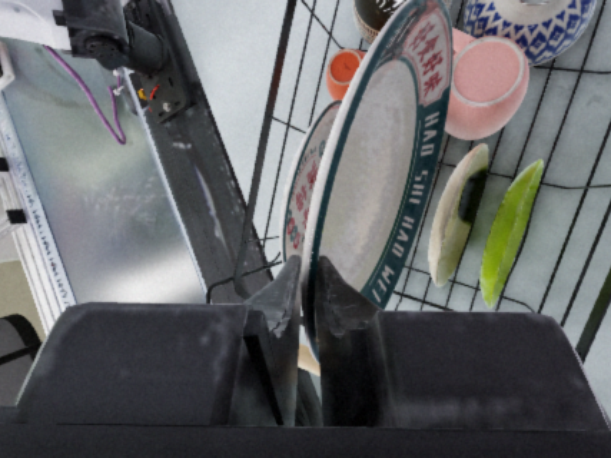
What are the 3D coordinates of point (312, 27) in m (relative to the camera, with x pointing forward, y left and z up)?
(0.459, -0.010, 0.278)

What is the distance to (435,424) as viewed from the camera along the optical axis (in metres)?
0.03

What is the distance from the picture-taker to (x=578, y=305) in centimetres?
37.8

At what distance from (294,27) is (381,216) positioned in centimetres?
36.1

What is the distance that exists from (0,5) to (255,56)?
28.7 centimetres

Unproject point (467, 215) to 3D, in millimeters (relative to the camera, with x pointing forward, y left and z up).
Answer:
(401, -196, 16)

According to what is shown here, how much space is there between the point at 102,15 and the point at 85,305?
19.66 inches

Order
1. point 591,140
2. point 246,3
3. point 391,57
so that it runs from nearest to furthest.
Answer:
point 391,57
point 591,140
point 246,3

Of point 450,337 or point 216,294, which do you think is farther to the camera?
point 216,294

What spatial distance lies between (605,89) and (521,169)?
10.9 centimetres

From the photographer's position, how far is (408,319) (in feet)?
0.12

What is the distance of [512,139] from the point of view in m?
0.39

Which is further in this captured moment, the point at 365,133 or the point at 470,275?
the point at 470,275

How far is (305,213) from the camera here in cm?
38.0

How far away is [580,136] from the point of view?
0.36 meters

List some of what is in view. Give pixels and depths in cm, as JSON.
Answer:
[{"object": "black dish rack", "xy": [603, 302], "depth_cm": 24.4}, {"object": "beige plate", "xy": [445, 245], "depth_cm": 38.4}, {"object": "bright green plate", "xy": [492, 284], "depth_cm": 28.6}]

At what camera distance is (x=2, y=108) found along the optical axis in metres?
0.71

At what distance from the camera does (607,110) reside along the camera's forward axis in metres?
0.35
